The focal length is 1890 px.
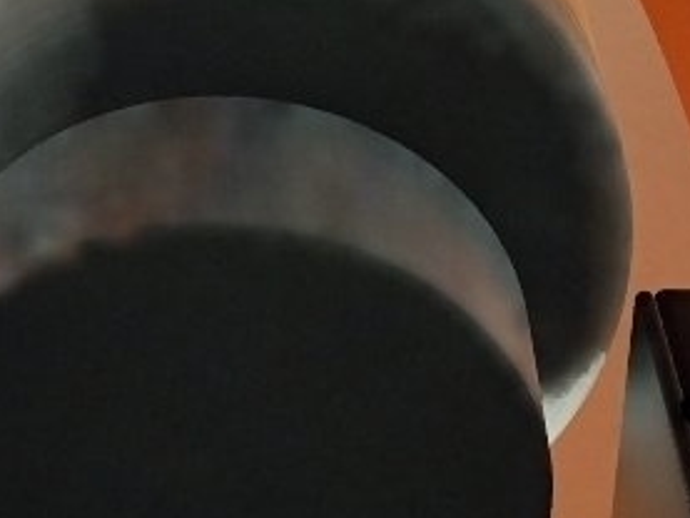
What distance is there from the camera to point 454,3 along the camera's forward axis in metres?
0.117

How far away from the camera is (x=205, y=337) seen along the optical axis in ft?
0.337

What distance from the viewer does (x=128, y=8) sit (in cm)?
11.5

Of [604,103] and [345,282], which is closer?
[345,282]

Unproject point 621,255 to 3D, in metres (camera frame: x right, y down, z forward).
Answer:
(0.019, 0.000, 0.128)

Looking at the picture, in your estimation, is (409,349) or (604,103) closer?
(409,349)

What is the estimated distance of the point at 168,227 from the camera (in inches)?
3.91

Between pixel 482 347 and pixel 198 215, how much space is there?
0.017 metres

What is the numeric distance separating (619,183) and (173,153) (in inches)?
1.36

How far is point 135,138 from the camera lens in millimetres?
108

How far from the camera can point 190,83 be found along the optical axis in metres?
0.116

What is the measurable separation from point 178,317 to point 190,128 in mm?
12

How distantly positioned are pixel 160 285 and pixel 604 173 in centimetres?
3.6

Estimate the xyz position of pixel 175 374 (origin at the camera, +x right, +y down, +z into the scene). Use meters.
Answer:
(-0.009, 0.006, 0.104)

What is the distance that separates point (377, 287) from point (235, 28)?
2.3 centimetres

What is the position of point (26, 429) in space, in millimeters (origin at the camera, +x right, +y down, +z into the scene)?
(-18, 10, 106)

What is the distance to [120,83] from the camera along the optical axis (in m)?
0.117

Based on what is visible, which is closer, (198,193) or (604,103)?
(198,193)

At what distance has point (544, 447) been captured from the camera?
0.353 ft

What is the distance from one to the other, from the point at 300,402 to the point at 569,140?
0.028 metres

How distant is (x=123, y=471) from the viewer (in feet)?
0.354
